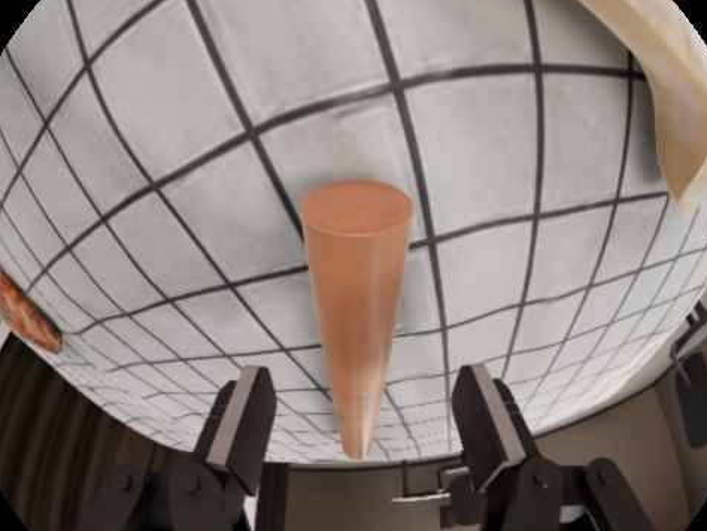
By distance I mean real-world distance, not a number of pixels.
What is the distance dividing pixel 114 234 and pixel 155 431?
0.41 m

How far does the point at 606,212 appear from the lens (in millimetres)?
77

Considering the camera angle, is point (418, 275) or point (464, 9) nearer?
point (464, 9)

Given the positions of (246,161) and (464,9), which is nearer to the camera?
(464,9)

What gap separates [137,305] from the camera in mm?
112

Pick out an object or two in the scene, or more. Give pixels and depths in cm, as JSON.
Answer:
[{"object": "wooden stick", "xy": [360, 299], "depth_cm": 6.7}]

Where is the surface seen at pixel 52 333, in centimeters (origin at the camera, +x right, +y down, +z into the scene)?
(-21.7, 4.7, 12.1)

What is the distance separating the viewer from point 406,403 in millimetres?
178

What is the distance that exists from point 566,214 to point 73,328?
27.3 centimetres

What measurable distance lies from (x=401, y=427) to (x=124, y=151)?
26.2cm

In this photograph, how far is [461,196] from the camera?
77 millimetres

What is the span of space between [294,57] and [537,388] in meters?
0.25

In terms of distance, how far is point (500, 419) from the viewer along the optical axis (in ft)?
0.20

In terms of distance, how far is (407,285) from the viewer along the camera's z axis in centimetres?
9.9

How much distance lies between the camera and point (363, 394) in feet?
0.35

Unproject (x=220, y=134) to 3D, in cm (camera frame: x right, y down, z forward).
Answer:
(-3.5, -3.4, 6.4)

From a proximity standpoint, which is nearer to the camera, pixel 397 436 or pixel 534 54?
pixel 534 54

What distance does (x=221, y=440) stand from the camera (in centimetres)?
5.6
